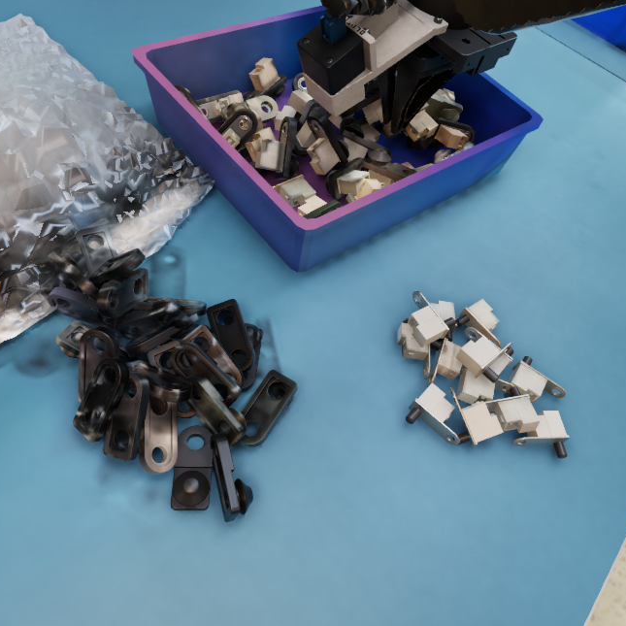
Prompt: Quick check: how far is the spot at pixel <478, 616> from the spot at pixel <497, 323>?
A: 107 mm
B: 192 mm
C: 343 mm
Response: B

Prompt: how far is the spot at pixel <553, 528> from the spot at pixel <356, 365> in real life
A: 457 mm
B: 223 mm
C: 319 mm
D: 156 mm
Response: D

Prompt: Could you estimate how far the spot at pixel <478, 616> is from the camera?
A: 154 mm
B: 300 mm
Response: B

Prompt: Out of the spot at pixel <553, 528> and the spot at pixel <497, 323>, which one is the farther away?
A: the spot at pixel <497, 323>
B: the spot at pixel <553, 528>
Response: A

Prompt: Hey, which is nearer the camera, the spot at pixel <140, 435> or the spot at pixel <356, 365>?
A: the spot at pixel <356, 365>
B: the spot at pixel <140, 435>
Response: B

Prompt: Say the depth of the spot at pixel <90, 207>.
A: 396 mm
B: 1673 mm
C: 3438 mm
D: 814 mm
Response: A

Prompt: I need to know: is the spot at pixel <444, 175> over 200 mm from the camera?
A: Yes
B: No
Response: A

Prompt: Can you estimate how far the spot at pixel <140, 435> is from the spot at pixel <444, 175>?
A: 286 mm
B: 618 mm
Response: A

